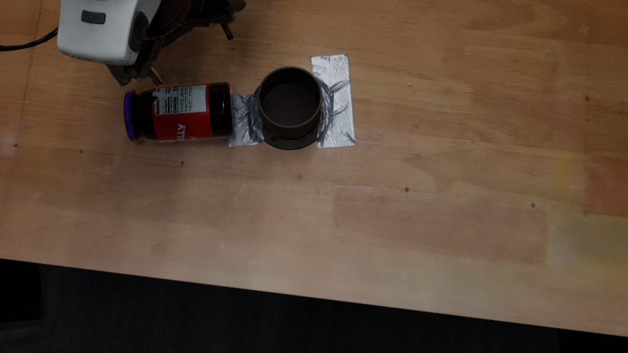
required jaw opening for the black holder (mm) = 78
range the silver tape strip seen at <335, 110> to the black holder seen at <291, 104> (mm) = 59
the black holder overall length (mm) = 112
max dimension of the jar seen at <168, 119> (mm) = 126
the jar seen at <168, 119> width, estimated (mm) = 71
